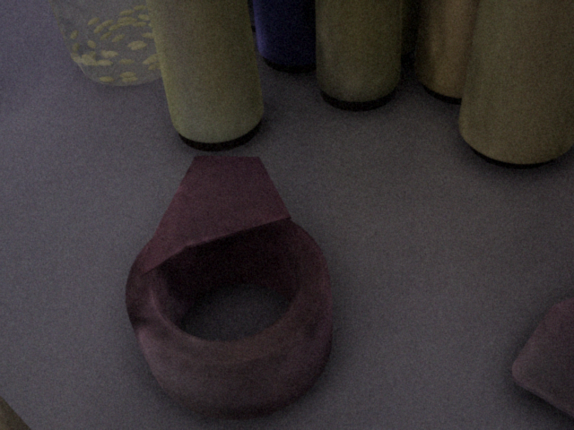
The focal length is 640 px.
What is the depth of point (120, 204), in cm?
26.3
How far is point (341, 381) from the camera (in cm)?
19.9
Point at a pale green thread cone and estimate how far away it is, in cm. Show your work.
Location: (212, 80)
Endpoints: (162, 79), (257, 63)
Span in the image = √((257 - 162)² + (79 - 63)²) = 96 px
Actual span ≈ 4.0 cm
Depth = focal length · actual span / span in the image = 640 · 4.0 / 96 = 26.7 cm
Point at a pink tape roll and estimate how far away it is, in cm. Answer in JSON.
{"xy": [215, 380], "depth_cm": 17.5}
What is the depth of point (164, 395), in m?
0.200
